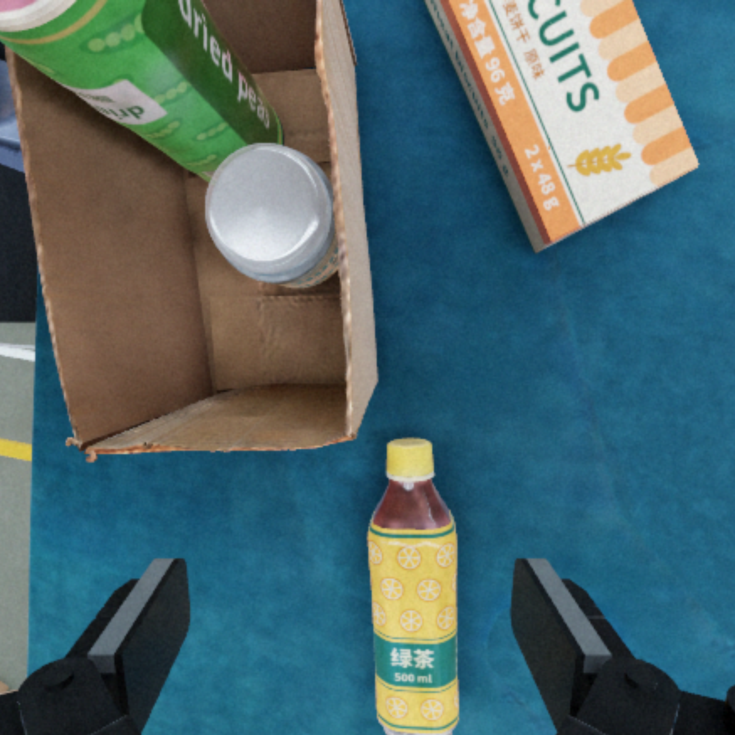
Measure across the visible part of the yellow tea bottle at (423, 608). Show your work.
True size ≈ 5.4 cm
Endpoints: (371, 609), (455, 608)
Size in pixels = √((455 − 371)² + (609 − 608)²) = 84 px
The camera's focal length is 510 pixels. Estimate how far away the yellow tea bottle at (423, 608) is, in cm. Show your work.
Distance = focal length × true size ÷ size in pixels = 510 × 5.4 ÷ 84 = 32.8 cm
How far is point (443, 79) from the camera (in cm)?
33.2
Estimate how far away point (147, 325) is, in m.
0.30
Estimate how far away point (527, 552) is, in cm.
37.1
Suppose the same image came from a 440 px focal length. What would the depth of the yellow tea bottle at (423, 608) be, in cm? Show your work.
Distance = focal length × true size ÷ size in pixels = 440 × 5.4 ÷ 84 = 28.3 cm
